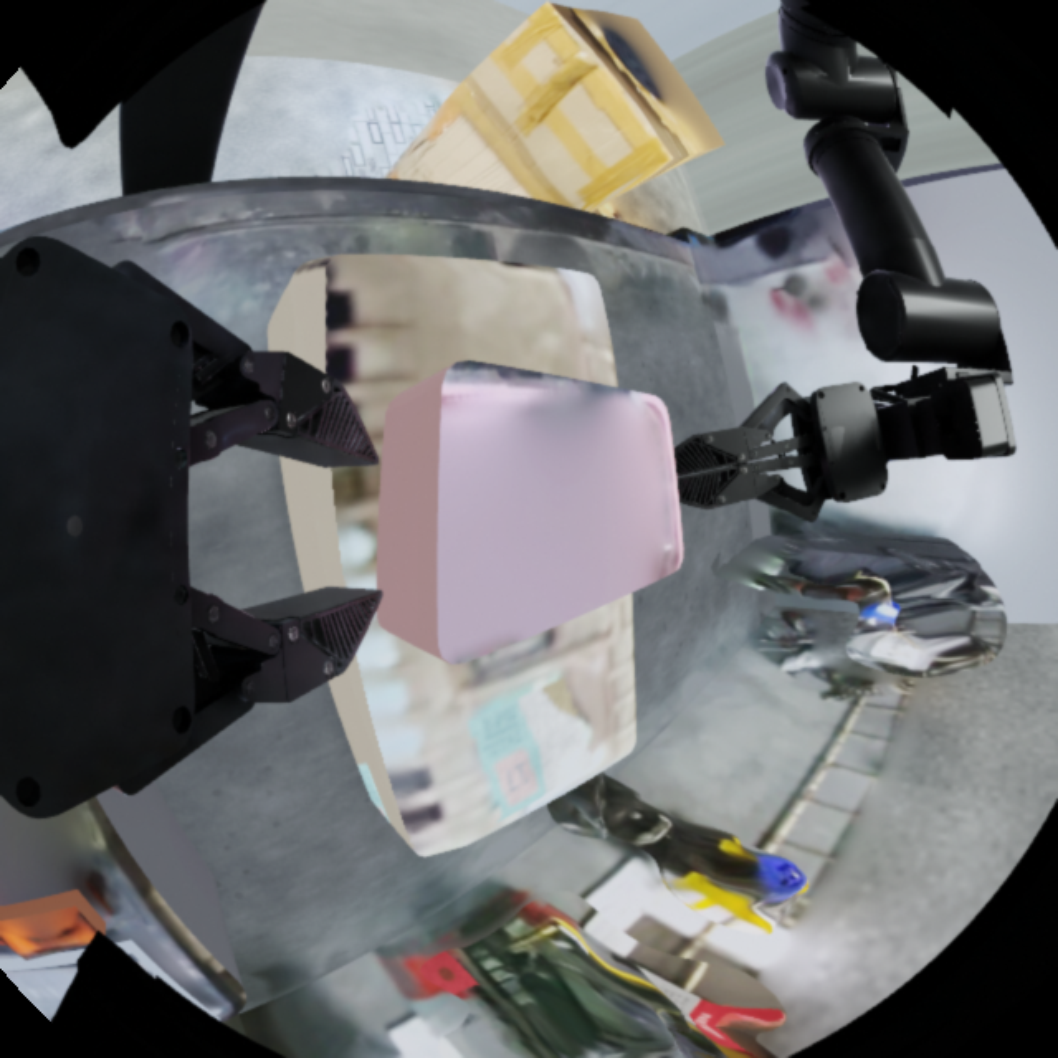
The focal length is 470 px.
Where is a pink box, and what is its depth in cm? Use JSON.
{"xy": [399, 433], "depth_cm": 20.7}
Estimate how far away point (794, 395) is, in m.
0.287
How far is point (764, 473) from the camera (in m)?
0.291
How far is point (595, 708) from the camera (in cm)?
32.4
